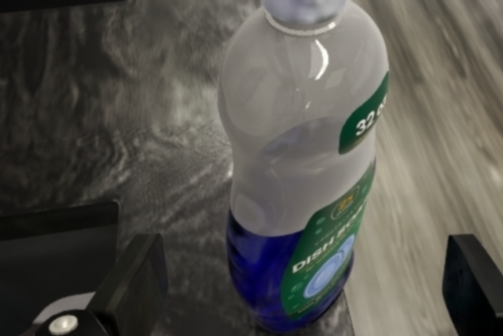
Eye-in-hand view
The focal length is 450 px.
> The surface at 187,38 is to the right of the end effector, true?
no
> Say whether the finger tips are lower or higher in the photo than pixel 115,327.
higher
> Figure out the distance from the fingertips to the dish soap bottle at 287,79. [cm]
5.4
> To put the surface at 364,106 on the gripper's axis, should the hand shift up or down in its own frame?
up
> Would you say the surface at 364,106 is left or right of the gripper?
right
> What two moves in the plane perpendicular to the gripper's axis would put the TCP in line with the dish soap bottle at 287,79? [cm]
left 0.6, up 4.9
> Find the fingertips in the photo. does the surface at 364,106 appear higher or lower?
higher
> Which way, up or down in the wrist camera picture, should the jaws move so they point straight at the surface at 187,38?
up
